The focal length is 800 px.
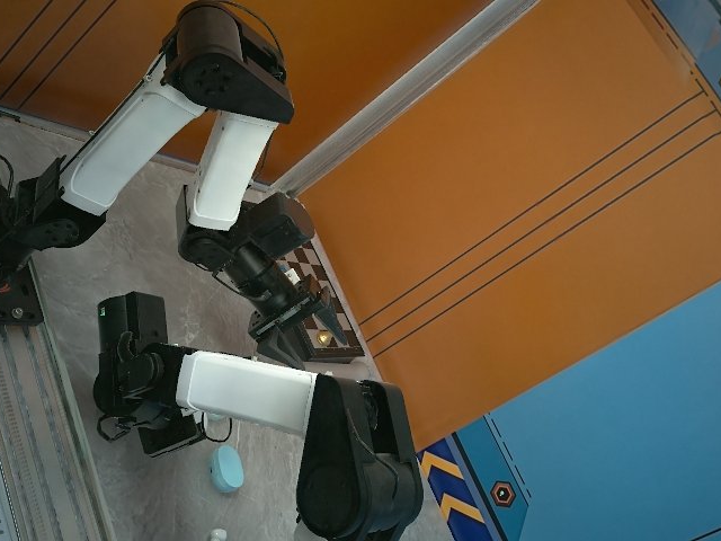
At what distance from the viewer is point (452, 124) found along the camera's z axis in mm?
1536

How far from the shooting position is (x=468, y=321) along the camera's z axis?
147.6 cm

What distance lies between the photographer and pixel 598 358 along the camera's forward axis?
1.340 m

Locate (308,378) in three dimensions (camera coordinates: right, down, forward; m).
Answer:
(-0.044, 0.091, 0.675)

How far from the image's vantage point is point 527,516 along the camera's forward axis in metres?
1.377

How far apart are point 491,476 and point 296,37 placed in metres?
0.829

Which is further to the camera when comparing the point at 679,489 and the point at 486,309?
the point at 486,309

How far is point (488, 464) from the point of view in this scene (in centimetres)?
142.5

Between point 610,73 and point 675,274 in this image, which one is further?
point 610,73

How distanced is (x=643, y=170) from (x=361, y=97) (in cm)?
55.2

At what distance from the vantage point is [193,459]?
1033mm

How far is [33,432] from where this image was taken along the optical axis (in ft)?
2.878

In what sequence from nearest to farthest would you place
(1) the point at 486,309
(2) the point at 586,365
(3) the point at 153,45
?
(3) the point at 153,45
(2) the point at 586,365
(1) the point at 486,309

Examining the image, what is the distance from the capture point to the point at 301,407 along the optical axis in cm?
66.7

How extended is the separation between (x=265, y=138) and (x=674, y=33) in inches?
32.08

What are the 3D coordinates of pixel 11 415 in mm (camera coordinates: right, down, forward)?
(-377, 157, 867)

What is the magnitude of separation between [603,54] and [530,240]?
0.344 meters
